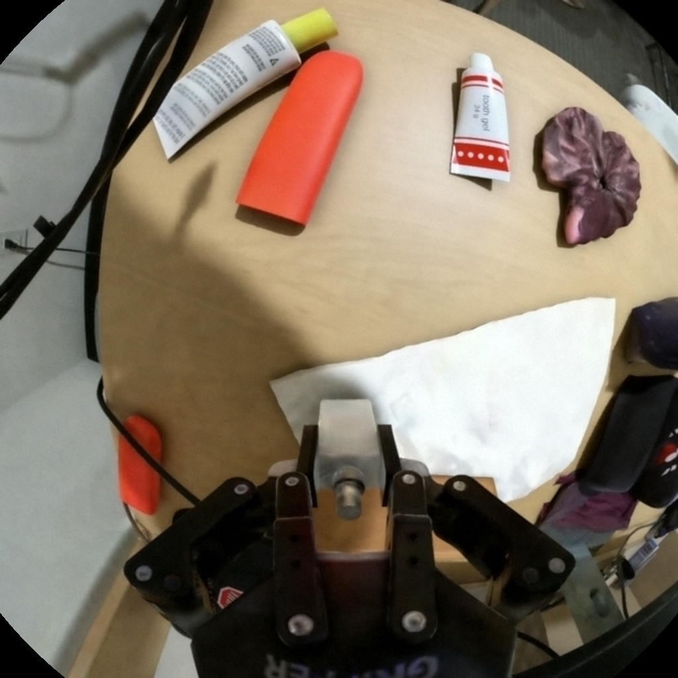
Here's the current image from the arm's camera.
1. Less than 10 cm between the lens and the black cable located at [100, 387]?
A) Yes
B) No
B
2. Let me check the distance from point [238, 308] to point [478, 317].
A) 8 cm
B) 15 cm
C) 2 cm
D) 4 cm
B
3. Report the depth value at the white tube located at [244, 58].
A) 11 cm
B) 6 cm
C) 38 cm
D) 20 cm
A
4. Report the depth value at the purple scrunchie located at [570, 143].
A) 8 cm
B) 12 cm
B
5. I need to know if point [486, 435] is closer than 30 cm to the camera.
A) Yes
B) No
A
6. Now determine: point [101, 573] or point [304, 4], which is farther from the camera?
A) point [101, 573]
B) point [304, 4]
A
7. Is point [391, 444] at a shallower depth than point [376, 532]?
A) Yes
B) No
A
